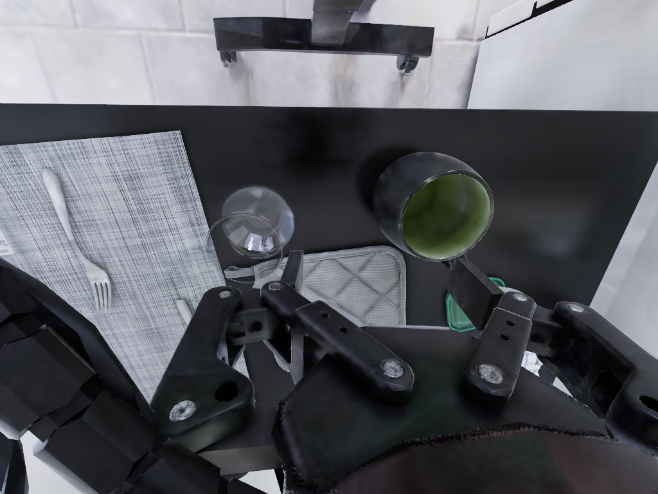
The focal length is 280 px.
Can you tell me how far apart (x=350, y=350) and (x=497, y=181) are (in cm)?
36.6

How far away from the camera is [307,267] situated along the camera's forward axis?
0.372m

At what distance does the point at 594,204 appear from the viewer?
381mm

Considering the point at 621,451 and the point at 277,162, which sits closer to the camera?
the point at 621,451

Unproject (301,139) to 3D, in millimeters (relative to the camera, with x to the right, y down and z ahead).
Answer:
(-32, -122, 316)

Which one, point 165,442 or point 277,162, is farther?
point 277,162

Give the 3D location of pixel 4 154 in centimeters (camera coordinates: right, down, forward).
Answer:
(-34.4, -9.9, 29.5)

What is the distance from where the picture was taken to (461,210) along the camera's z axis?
1.023 ft

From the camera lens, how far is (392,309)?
41.1 centimetres

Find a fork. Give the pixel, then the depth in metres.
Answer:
(99, 275), 0.358 metres

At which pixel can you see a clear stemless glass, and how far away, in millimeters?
[251, 224], 346 millimeters

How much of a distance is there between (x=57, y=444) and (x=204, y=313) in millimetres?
55

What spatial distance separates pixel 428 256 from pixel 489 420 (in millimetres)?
213

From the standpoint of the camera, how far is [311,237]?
366 mm

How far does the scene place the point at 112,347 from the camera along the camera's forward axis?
0.411 metres

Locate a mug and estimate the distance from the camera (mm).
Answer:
(442, 222), 334 mm

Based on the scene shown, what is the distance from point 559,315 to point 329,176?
268 mm

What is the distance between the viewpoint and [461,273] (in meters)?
0.148

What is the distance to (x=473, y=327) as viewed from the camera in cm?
44.6

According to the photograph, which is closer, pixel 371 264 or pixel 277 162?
pixel 277 162
